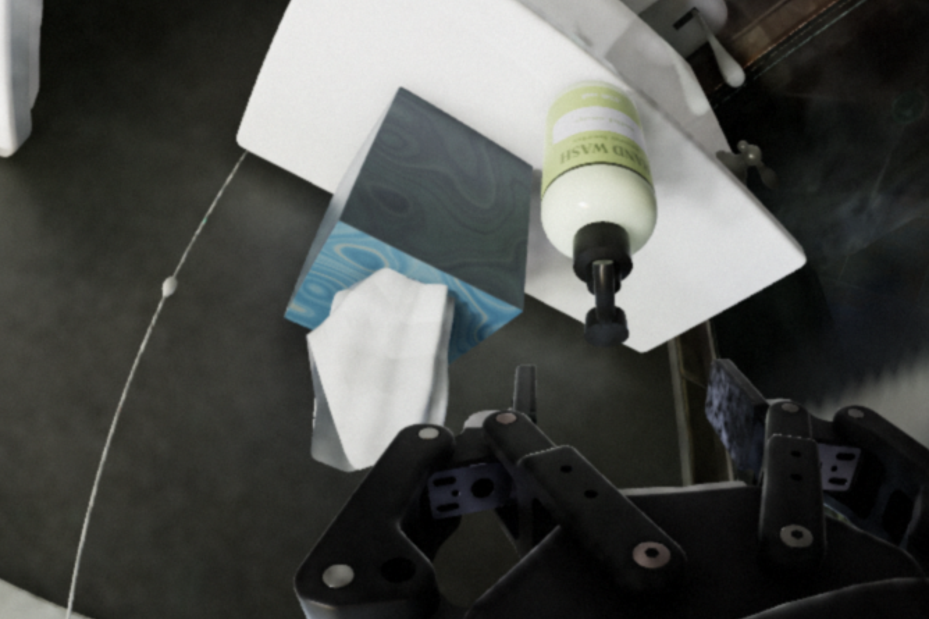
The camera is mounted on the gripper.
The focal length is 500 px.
* **hand-cam up/down offset from the gripper's centerline to the blue tissue box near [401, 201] (cm):** up 5.4
* **the blue tissue box sideways correction (cm):** left 10.1
* **tool tip to the soap bottle (cm):** 9.4
* **the white tissue sheet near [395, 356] lateral side relative to the gripper:** left
